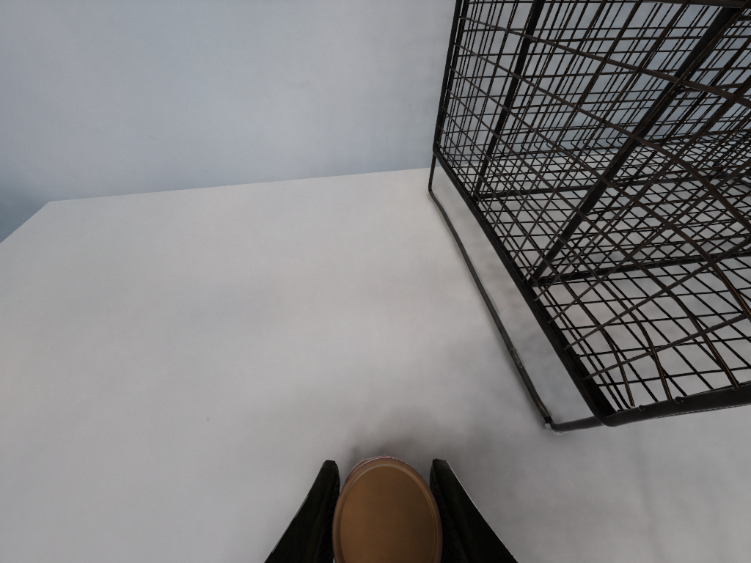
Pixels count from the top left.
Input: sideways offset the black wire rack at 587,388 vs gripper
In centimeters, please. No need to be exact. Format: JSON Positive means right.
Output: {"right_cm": 8}
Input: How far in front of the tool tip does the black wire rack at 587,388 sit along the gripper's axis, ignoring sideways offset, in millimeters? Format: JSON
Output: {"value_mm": 8}
